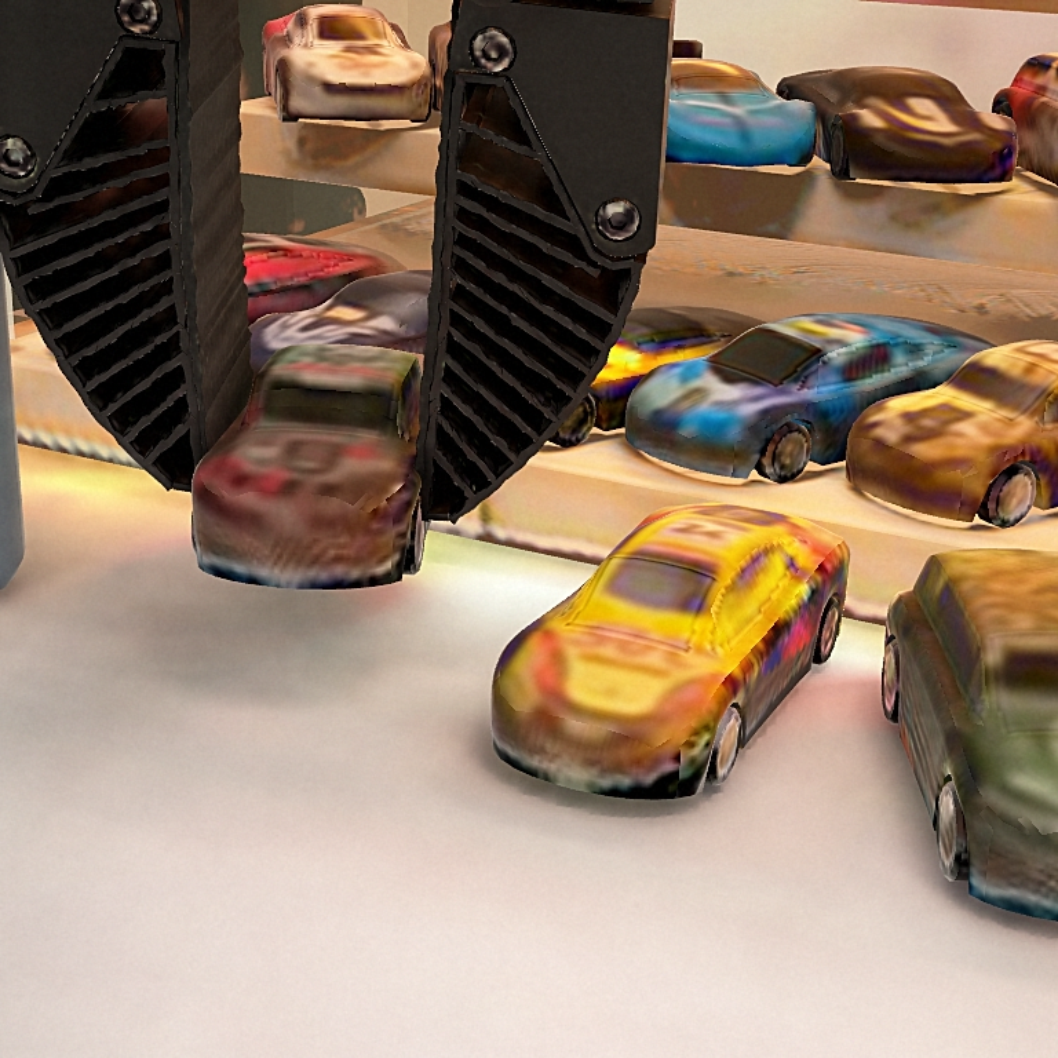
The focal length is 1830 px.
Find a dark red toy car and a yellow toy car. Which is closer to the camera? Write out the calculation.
Dark red toy car: at (332, 423), depth ≈ 24.5 cm
Yellow toy car: at (587, 693), depth ≈ 22.1 cm
Compare the depths: 22.1 < 24.5
Closer to the camera: yellow toy car
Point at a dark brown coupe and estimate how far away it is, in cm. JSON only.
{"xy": [916, 127], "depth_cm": 30.8}
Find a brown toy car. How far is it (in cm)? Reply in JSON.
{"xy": [981, 437], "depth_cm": 27.0}
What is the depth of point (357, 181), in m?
0.36
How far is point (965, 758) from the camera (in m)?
0.20
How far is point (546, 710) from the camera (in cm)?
22.1
